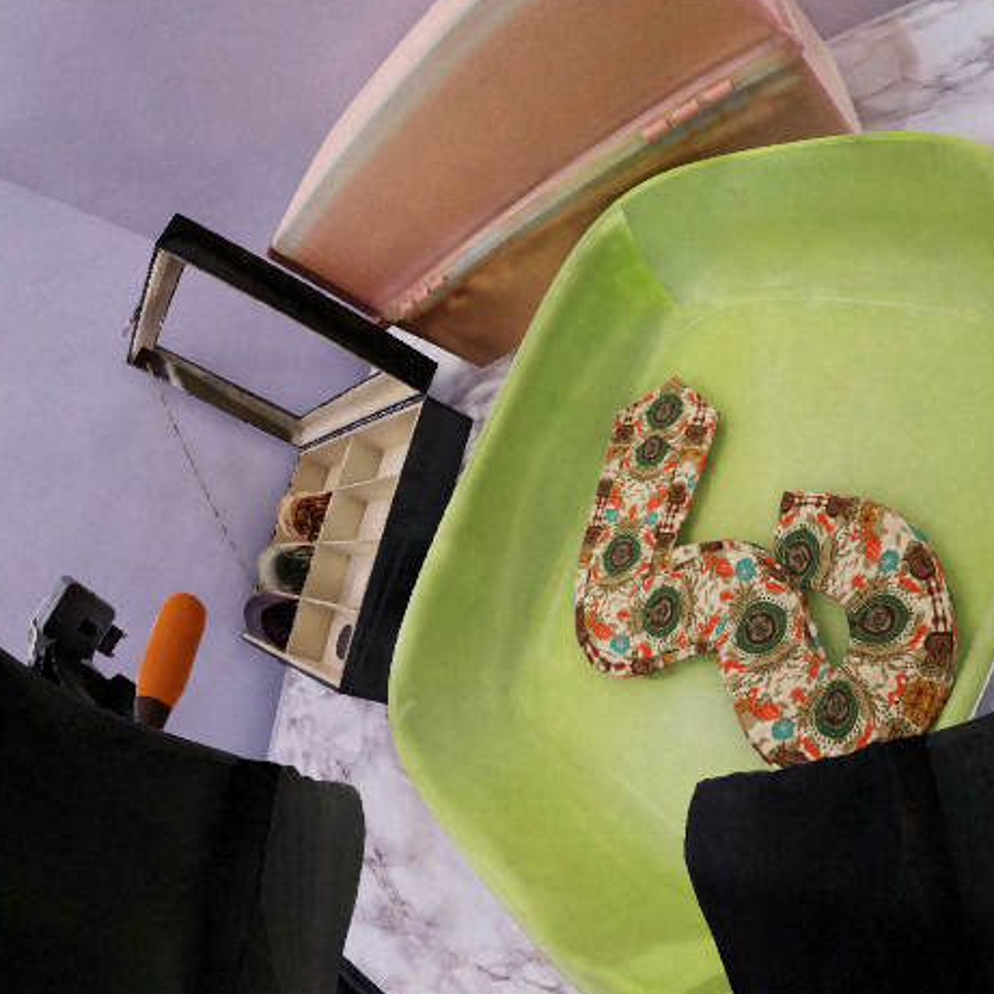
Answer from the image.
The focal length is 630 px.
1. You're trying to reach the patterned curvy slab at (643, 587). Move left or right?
Right.
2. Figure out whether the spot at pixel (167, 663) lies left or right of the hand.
Left.
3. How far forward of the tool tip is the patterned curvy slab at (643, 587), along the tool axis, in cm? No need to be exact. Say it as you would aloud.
Twenty-two centimetres.
